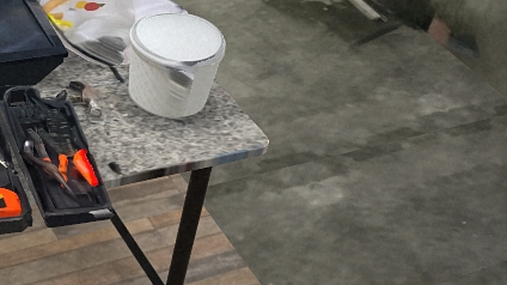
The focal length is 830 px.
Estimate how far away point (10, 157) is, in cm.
137.7
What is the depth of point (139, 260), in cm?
203.1
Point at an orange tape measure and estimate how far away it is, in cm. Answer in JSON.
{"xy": [1, 202], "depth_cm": 129.6}
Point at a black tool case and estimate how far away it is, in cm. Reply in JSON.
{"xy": [97, 205], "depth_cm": 134.1}
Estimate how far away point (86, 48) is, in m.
1.63
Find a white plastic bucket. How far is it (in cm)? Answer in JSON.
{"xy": [158, 77], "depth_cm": 152.9}
